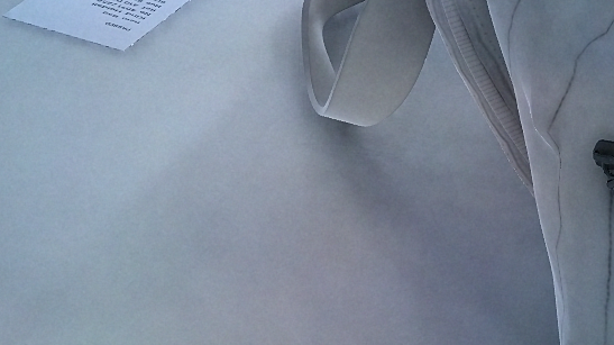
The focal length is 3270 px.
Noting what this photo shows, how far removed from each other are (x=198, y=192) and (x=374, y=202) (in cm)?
6.6

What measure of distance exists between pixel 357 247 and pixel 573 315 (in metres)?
0.148

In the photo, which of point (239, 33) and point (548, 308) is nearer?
point (548, 308)

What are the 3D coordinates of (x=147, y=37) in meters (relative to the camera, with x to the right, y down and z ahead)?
(-0.064, -0.054, 1.315)

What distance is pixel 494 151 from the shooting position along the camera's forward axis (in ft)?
4.132

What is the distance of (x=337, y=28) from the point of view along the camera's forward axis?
1.347 meters

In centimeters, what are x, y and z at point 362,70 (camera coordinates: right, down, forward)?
(2.0, -3.7, 119.0)

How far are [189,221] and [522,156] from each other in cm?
12.9

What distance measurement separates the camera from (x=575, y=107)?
1.022 m

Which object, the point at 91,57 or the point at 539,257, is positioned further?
the point at 91,57

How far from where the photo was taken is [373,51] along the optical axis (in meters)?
1.184

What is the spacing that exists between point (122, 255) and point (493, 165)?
0.174 meters

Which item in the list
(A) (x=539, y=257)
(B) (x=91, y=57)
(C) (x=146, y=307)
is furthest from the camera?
(B) (x=91, y=57)

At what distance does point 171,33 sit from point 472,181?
0.159m

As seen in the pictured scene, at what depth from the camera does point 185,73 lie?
4.225 ft

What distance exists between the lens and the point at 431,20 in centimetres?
118.9

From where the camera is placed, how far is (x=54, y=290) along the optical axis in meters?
1.113

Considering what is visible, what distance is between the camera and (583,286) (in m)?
1.034

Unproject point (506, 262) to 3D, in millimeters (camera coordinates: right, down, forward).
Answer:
(72, 32, 1175)

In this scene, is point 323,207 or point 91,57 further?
point 91,57

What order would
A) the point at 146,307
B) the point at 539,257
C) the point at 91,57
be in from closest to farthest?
the point at 146,307, the point at 539,257, the point at 91,57

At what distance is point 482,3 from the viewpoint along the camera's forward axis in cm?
109.9

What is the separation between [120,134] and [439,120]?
0.131 m
